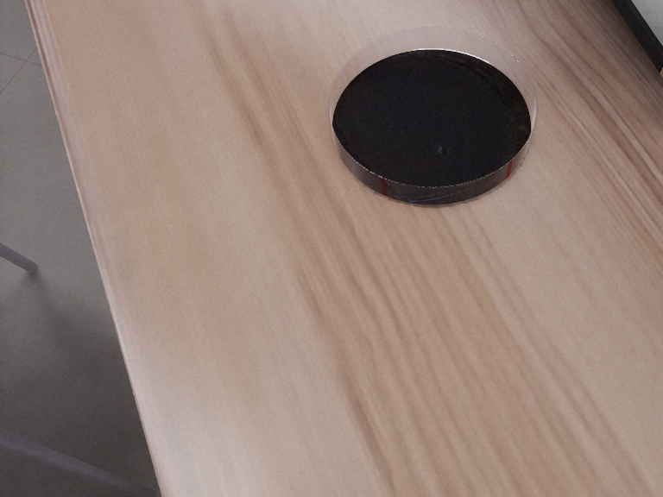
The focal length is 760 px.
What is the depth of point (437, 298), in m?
0.287
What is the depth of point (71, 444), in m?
1.045
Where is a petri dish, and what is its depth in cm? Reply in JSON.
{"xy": [417, 143], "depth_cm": 32.1}
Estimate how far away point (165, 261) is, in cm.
30.4
